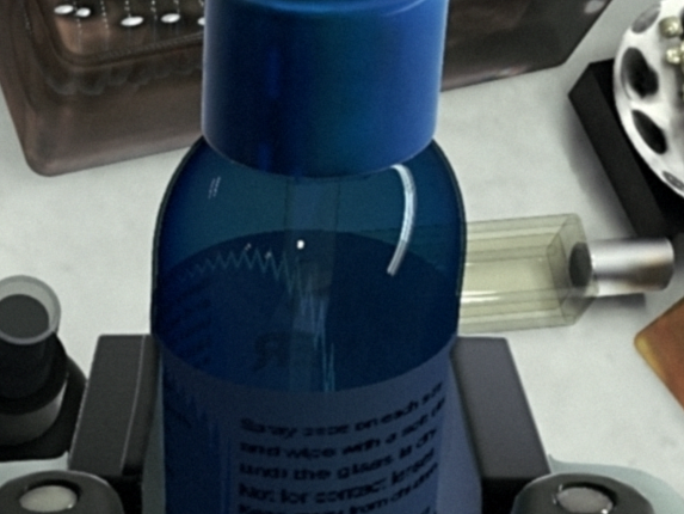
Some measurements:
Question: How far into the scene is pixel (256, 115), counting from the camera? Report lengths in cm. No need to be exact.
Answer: 16cm.

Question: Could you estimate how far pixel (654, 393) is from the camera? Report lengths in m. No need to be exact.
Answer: 0.57m.

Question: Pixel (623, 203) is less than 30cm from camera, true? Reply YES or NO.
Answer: NO.

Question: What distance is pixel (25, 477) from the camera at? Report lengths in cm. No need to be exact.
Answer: 14cm.

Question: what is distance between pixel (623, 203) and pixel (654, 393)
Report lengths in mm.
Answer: 71mm.

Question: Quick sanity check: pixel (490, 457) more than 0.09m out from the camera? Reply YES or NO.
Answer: YES.

